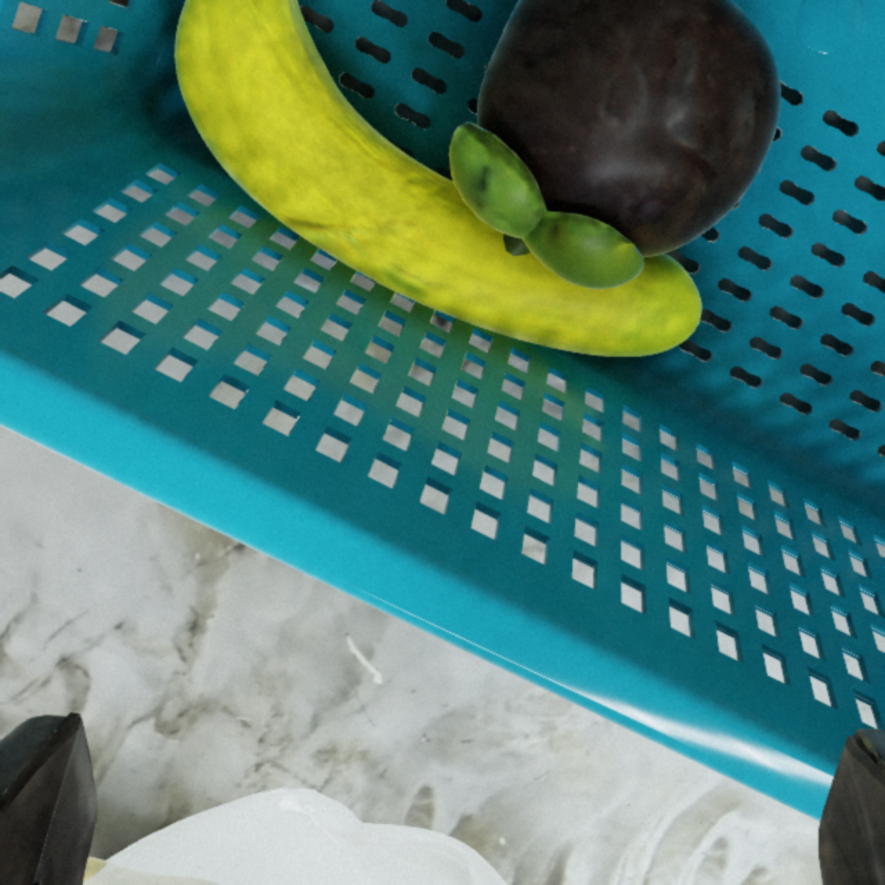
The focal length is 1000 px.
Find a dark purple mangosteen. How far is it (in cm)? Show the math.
Location: (665, 115)
Endpoints: (489, 63), (747, 189)
Span in pixels = sqrt((747 - 489)^2 + (189 - 63)^2) = 287 px
Real span: about 5.9 cm
Depth = focal length * real span / span in pixels = 1000 * 5.9 / 287 = 20.6 cm
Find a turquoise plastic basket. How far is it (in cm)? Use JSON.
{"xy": [141, 430], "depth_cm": 16.4}
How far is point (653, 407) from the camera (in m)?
0.256
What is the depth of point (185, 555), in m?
0.291
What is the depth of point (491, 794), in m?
0.313
